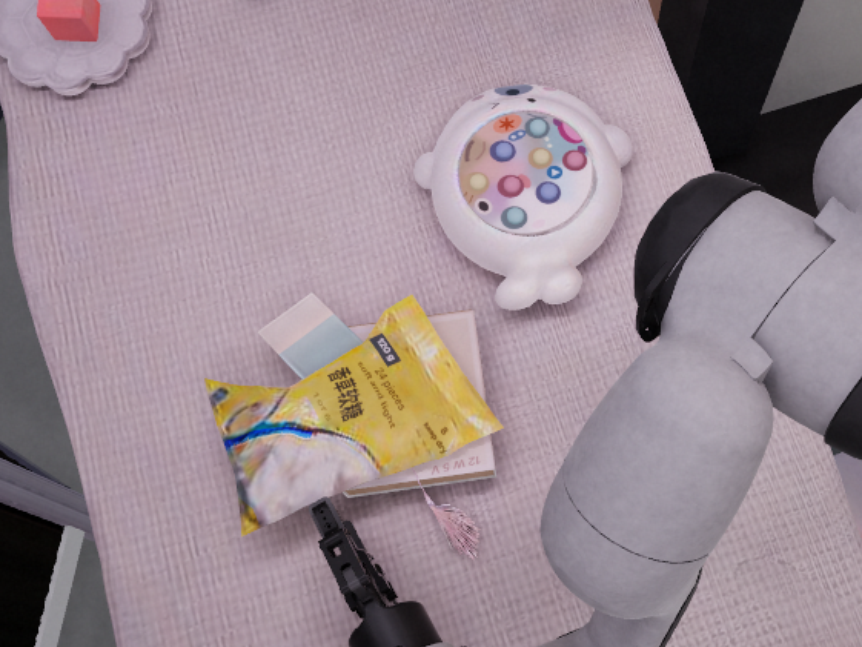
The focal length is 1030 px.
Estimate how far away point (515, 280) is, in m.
1.064
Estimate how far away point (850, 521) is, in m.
1.035
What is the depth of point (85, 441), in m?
1.074
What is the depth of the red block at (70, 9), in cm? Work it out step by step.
Physical size ≈ 6.7 cm
Edge pixels: (36, 9), (99, 9)
Apparent size = 99 - 36 = 63 px
Depth = focal length * physical size / apparent size = 1030 * 6.7 / 63 = 109.5 cm
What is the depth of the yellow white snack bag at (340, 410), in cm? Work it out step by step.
Physical size ≈ 24.0 cm
Edge pixels: (229, 456), (457, 363)
Apparent size = sqrt((457 - 229)^2 + (456 - 363)^2) = 246 px
Depth = focal length * physical size / apparent size = 1030 * 24.0 / 246 = 100.5 cm
